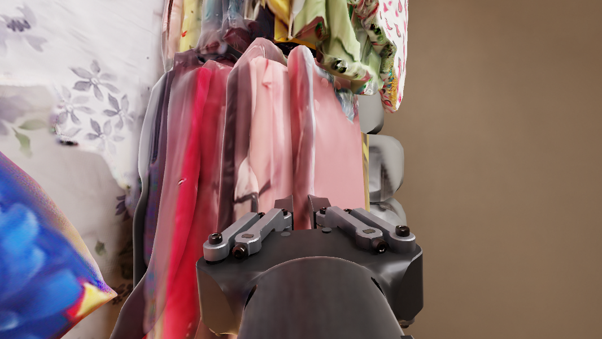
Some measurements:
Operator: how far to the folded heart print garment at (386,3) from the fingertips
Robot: 32.0 centimetres.
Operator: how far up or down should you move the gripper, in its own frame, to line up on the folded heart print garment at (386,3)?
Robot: Up: 22.2 centimetres.
